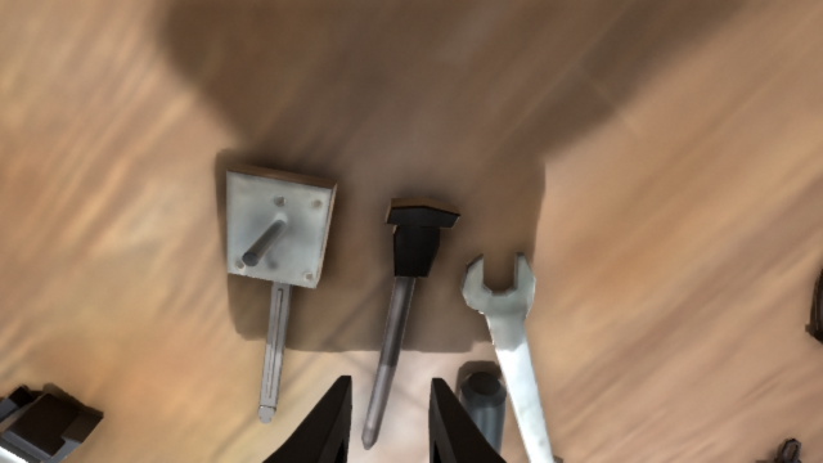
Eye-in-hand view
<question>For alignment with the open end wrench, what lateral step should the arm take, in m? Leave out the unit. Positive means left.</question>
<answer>-0.042</answer>
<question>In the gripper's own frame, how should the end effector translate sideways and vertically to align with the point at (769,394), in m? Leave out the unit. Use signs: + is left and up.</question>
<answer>(-0.157, -0.045)</answer>
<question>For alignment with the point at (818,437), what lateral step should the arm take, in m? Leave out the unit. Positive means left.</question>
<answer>-0.188</answer>
